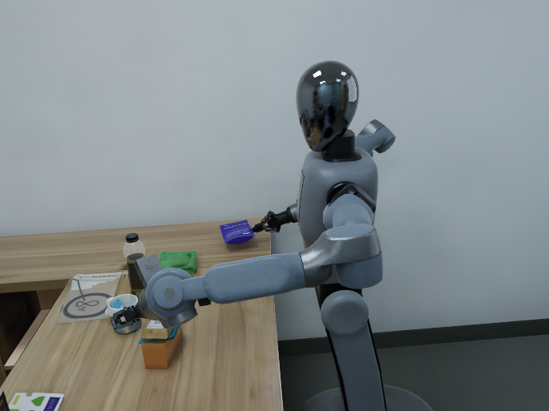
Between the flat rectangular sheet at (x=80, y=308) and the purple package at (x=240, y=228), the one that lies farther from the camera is the purple package.
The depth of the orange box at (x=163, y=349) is 1.46 m.
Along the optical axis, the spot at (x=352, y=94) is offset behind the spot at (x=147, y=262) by 0.36 m.
